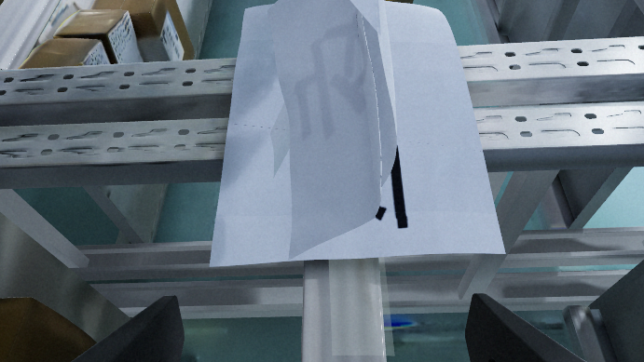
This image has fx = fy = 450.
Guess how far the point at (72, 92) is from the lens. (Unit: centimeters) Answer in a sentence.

Along the camera's viewing axis, the point at (72, 92) is 42.5 cm out.

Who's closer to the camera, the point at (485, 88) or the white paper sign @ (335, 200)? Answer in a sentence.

The nearer to the camera, of the point at (485, 88) and the white paper sign @ (335, 200), is the white paper sign @ (335, 200).

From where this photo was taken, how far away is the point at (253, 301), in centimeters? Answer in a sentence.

In this image, the depth of the point at (253, 301) is roughly 72.5 cm.

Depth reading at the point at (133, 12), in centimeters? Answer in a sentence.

The point at (133, 12) sits 60.3 cm from the camera.

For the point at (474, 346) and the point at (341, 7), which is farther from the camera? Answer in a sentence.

Ranking the point at (474, 346) and the point at (341, 7) by depth, the farther comes out as the point at (341, 7).

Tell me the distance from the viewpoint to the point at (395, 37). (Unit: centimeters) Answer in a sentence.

In this image, the depth of the point at (395, 37) is roughly 43.1 cm.

